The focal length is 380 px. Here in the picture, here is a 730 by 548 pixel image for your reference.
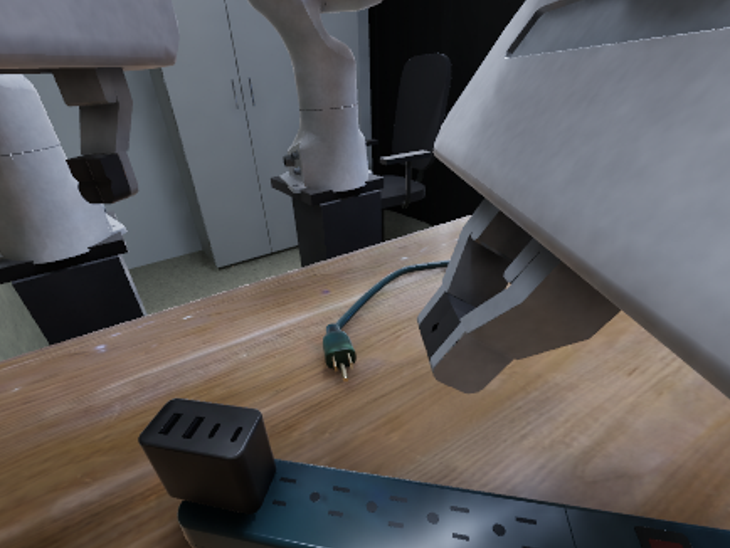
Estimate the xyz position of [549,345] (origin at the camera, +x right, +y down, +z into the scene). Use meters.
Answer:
(0.046, 0.020, 0.098)

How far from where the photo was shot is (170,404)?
17.3 cm

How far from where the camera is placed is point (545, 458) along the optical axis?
0.751ft

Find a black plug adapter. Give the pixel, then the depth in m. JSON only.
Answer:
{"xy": [226, 441], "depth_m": 0.152}

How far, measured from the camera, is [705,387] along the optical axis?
282mm

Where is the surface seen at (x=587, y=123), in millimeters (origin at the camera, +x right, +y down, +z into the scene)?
(45, -29, 87)

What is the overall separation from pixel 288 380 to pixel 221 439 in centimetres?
14.5

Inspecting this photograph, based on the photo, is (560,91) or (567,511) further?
(567,511)

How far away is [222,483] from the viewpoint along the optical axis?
15.3 centimetres

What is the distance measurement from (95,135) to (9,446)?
0.251 m

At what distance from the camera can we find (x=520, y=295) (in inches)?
3.50

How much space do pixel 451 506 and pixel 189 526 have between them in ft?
0.413

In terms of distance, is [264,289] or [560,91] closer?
[560,91]

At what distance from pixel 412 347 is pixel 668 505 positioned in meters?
0.189

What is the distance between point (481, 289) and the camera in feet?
0.417

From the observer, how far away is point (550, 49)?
0.128 m

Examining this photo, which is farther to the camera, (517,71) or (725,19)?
(517,71)

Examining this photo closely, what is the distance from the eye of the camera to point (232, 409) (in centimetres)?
16.9
